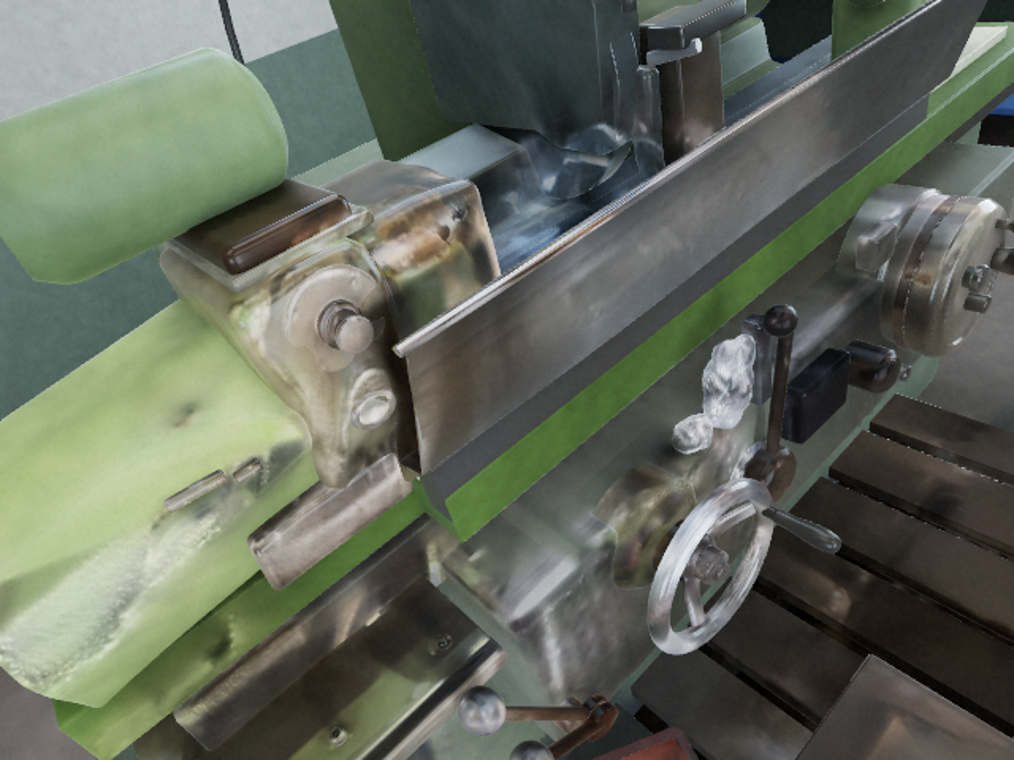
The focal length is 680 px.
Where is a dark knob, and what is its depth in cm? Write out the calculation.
Position in the image: (875, 369)
Edge pixels: (862, 389), (877, 345)
Size in pixels = sqrt((877 - 862)^2 + (389 - 345)^2) = 46 px
Actual size ≈ 6.3 cm
Depth = focal length * actual size / size in pixels = 680 * 6.3 / 46 = 93.1 cm
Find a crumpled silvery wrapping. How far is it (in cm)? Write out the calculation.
Position in the image: (726, 379)
Edge pixels: (694, 451), (751, 335)
Size in pixels = sqrt((751 - 694)^2 + (451 - 335)^2) = 129 px
Actual size ≈ 14.4 cm
Depth = focal length * actual size / size in pixels = 680 * 14.4 / 129 = 75.9 cm
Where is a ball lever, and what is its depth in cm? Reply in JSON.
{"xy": [476, 703], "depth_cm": 57.9}
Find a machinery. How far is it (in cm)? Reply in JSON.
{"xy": [306, 363], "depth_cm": 52.4}
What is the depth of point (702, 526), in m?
0.654
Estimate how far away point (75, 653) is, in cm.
48.6
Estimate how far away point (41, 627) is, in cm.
47.0
